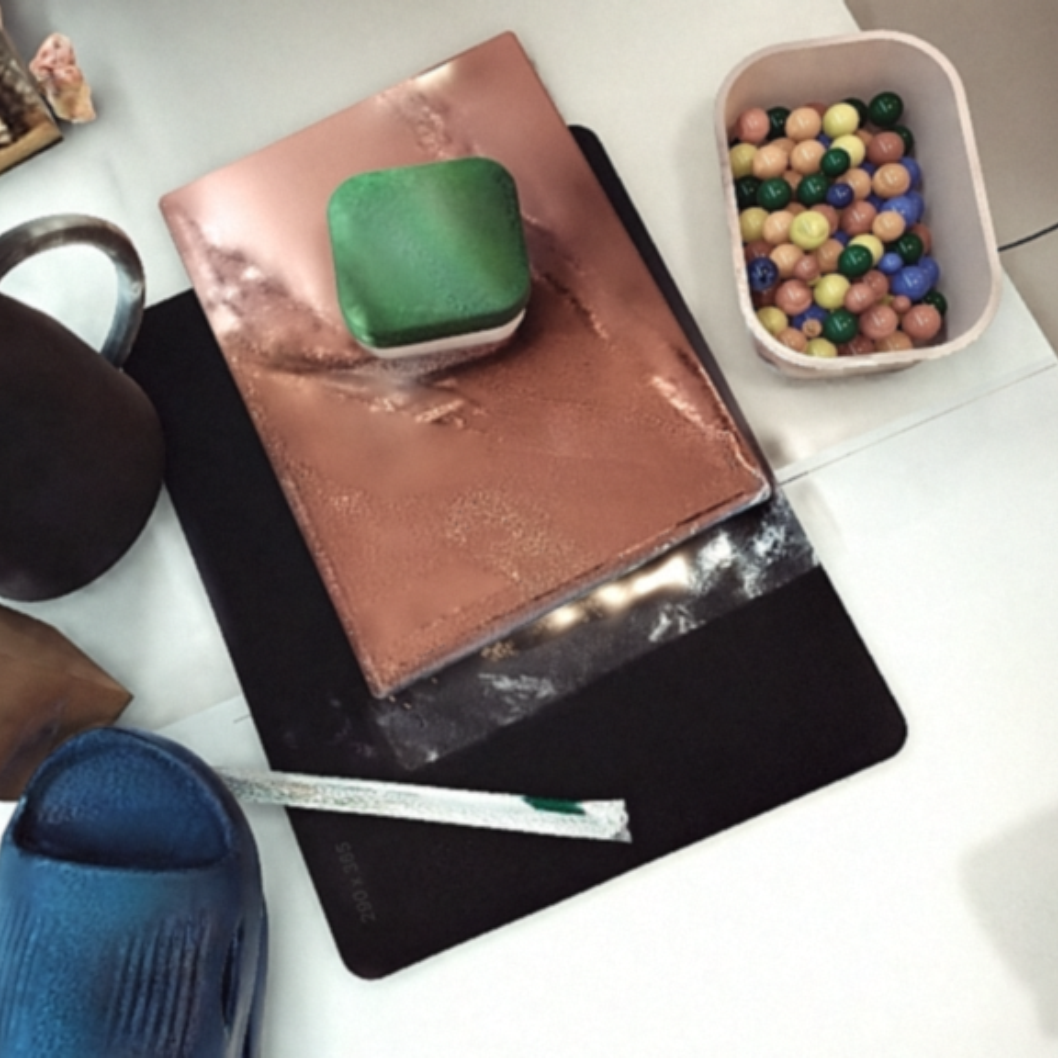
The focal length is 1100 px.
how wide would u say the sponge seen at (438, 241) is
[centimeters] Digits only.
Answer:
9.3
